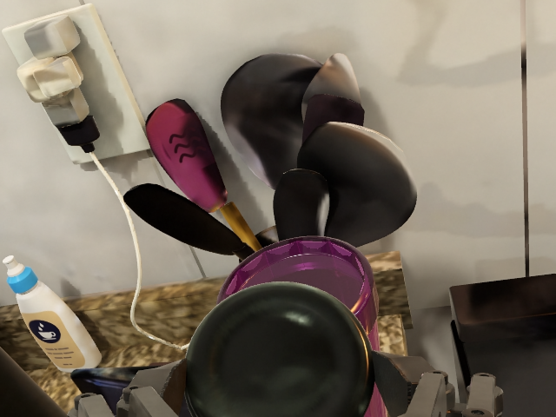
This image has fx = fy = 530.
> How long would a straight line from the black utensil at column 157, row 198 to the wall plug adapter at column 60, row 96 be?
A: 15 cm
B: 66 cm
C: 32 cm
A
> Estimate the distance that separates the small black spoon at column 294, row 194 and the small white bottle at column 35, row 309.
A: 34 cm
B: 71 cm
A
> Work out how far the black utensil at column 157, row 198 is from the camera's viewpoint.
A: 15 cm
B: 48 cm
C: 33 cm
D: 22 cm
C
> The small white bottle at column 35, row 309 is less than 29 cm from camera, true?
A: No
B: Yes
A
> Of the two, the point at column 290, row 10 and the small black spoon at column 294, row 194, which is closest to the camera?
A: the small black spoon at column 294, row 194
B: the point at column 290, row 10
A
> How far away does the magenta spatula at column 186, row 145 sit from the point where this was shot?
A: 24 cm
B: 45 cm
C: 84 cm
B
